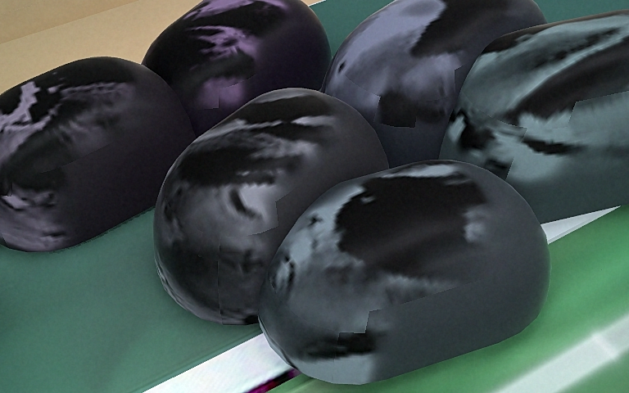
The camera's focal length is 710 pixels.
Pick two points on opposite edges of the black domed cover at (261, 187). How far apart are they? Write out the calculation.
Actual size: about 20.9 cm
Opposite edges: (170, 296), (337, 99)
Apparent size = sqrt((337 - 170)^2 + (296 - 99)^2) = 258 px
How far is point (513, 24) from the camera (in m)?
0.637
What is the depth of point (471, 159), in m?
0.593
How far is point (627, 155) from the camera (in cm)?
58.8
